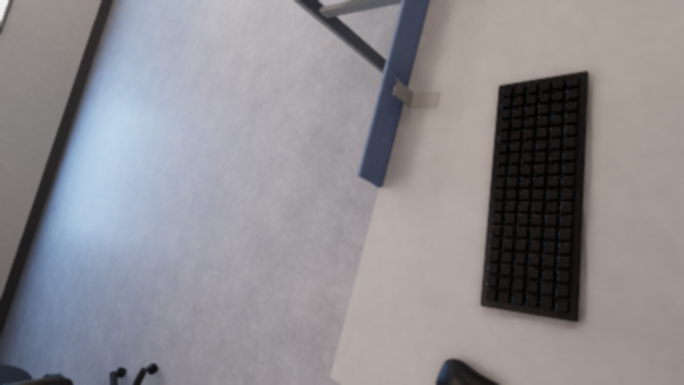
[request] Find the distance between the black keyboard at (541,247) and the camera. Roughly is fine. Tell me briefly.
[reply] 0.6 metres.
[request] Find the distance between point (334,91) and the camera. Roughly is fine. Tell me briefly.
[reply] 2.0 metres.
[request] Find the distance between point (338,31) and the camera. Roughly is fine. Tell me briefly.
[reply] 1.5 metres.
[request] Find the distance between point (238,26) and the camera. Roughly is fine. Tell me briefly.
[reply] 2.8 metres.
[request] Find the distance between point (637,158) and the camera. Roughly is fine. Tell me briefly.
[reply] 0.6 metres.
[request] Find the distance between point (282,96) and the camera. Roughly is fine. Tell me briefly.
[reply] 2.3 metres.
